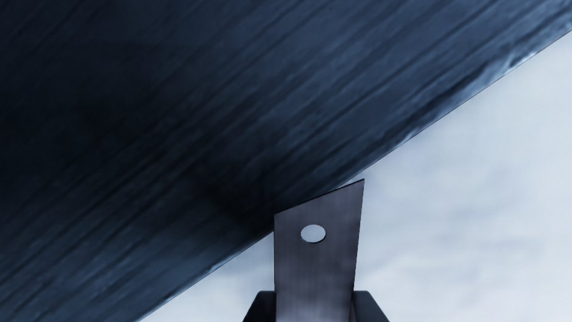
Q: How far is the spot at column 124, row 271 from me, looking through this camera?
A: About 152 mm.
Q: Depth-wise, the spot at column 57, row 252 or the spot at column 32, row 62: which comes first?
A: The spot at column 32, row 62.
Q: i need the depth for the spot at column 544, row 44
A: About 118 mm.
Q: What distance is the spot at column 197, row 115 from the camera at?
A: About 126 mm.
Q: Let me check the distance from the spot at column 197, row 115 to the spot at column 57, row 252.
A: About 55 mm.
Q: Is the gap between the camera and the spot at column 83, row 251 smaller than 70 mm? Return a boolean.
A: False
